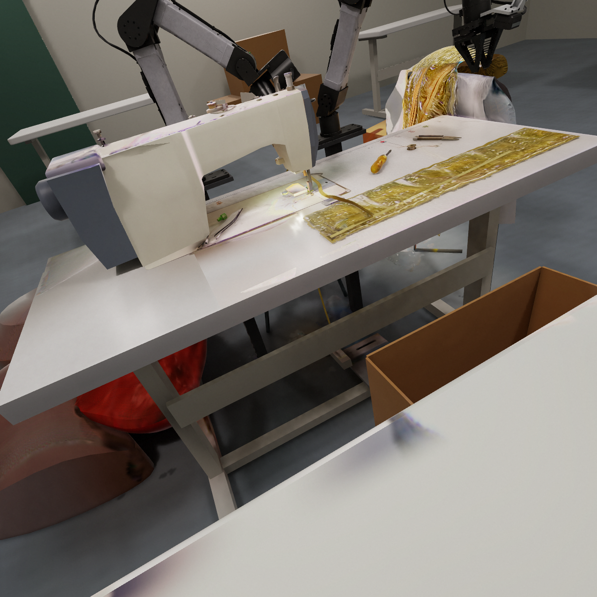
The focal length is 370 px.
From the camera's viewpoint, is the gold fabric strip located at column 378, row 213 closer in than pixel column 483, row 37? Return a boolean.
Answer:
true
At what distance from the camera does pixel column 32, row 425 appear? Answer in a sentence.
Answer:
The estimated depth of pixel column 32, row 425 from the camera is 106.8 centimetres.
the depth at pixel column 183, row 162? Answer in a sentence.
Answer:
The depth of pixel column 183, row 162 is 69.6 centimetres.
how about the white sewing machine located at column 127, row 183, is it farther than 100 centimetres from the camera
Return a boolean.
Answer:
false
